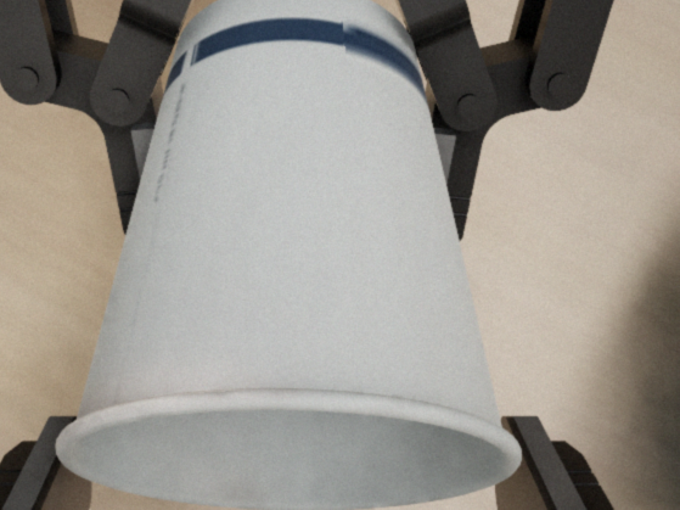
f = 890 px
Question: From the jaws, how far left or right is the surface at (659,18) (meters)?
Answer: right by 0.141

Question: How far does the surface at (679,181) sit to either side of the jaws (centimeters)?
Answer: right by 14.6

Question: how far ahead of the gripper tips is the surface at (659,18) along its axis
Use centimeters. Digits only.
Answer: 18.0

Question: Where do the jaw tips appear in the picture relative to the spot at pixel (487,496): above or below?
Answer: above

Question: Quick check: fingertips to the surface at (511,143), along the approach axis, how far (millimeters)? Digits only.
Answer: 162

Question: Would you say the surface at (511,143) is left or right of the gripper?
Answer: right

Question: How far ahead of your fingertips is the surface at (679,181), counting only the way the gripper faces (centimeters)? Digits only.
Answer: 15.6

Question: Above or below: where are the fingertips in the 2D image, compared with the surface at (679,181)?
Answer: below

